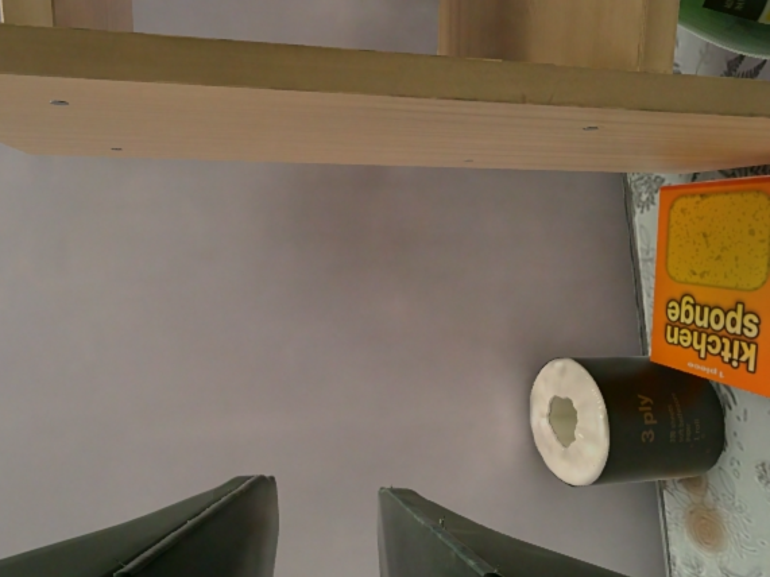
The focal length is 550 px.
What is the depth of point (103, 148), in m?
0.317
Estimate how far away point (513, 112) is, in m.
0.213
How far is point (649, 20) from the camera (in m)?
0.203
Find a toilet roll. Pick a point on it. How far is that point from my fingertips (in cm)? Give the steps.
Where the fingertips would meet: at (325, 470), depth ≈ 8.6 cm
Toilet roll: at (630, 444), depth ≈ 40.0 cm
Ahead = object depth - fingertip depth = 40.0 - 8.6 = 31.4 cm
Right of the fingertips ≈ 21.4 cm
Down from the fingertips ≈ 6.5 cm
Distance = √(ahead² + right² + down²) = √(31.4² + 21.4² + 6.5²) = 38.6 cm
